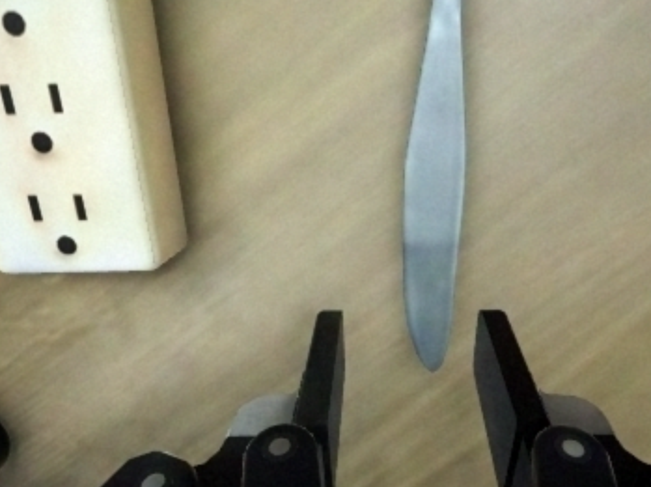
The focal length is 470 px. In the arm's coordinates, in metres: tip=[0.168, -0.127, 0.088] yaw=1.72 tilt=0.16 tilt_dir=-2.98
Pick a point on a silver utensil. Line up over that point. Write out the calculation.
Silver utensil: pixel (426, 211)
Going straight down, the gripper lands at: (403, 280)
Offset right in the image ≈ 0.008 m
Offset up in the image ≈ 0.025 m
Image right, in the arm's axes = (cos(yaw), sin(yaw)) = (cos(1.72), sin(1.72)) = (-0.149, 0.989)
Image up, in the arm's axes = (-sin(yaw), cos(yaw)) = (-0.989, -0.149)
Move = offset right × image right + offset up × image up = 0.008 × (-0.149, 0.989) + 0.025 × (-0.989, -0.149) = (-0.026, 0.004) m
New position = tip + move = (0.168, -0.127) + (-0.026, 0.004) = (0.142, -0.123) m
Length of the move = √((-0.026)² + 0.004²) = 0.026 m
Lined up before moving (within 0.02 m)? 0.026 ≥ 0.02, so no
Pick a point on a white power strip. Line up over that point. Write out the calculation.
White power strip: pixel (83, 196)
Going straight down, the gripper lands at: (403, 280)
Offset right in the image ≈ -0.090 m
Offset up in the image ≈ 0.035 m
Image right, in the arm's axes = (cos(yaw), sin(yaw)) = (cos(1.72), sin(1.72)) = (-0.149, 0.989)
Image up, in the arm's axes = (-sin(yaw), cos(yaw)) = (-0.989, -0.149)
Move = offset right × image right + offset up × image up = -0.090 × (-0.149, 0.989) + 0.035 × (-0.989, -0.149) = (-0.021, -0.094) m
New position = tip + move = (0.168, -0.127) + (-0.021, -0.094) = (0.147, -0.221) m
Length of the move = √((-0.021)² + (-0.094)²) = 0.096 m
Lined up before moving (within 0.02 m)? 0.096 ≥ 0.02, so no
